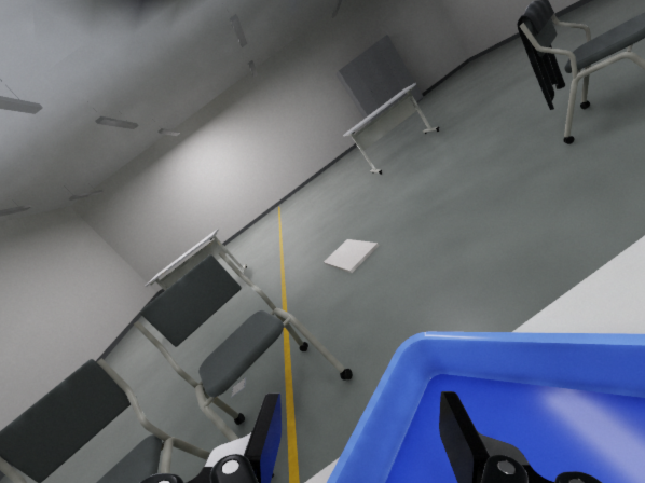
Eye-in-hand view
Q: Forward distance along the gripper's axis, fingertips to point (538, 432)?
A: 5 inches
Q: Estimate the gripper-frame move that brings the fingertips to point (394, 447).
A: 2 inches to the right, 7 inches down, 7 inches forward
Q: How much should the claw move across and up or down to aim at point (538, 432)?
A: 6 inches to the right, 4 inches down
